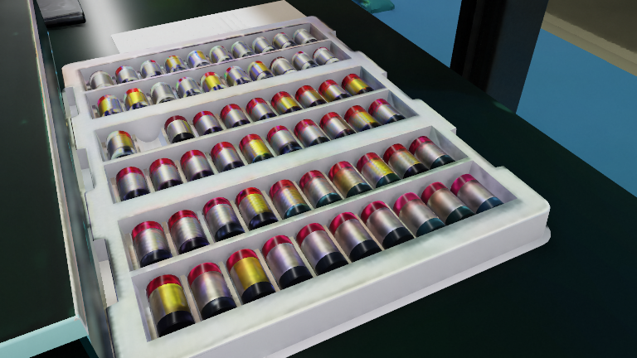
For pixel x=610, y=154 and pixel x=298, y=332, which is farther from the camera? Format: JSON Answer: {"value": "pixel x=610, y=154"}
In terms of depth, which comes first from the camera: pixel x=523, y=112 or pixel x=132, y=118? Format: JSON Answer: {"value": "pixel x=132, y=118"}
Quick check: how far is pixel x=416, y=153 from pixel x=523, y=112? Report lengths in inches. A rough figure will do. Format: JSON Answer: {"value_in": 63}
Pixel x=4, y=88 to pixel x=132, y=118, how far? Report lengths in inches. A rough figure will do. Format: JSON Answer: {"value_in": 3}
Now determine: pixel x=560, y=292 or pixel x=4, y=88, which is farther from the camera? Format: JSON Answer: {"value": "pixel x=4, y=88"}
depth from camera for pixel x=416, y=153
Report lengths in inches. A rough figure will do. Format: JSON Answer: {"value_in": 14}
Quick check: how far is pixel x=298, y=332 from pixel x=560, y=292? Report lengths in inches. A rough figure will do. Format: JSON Answer: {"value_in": 6}
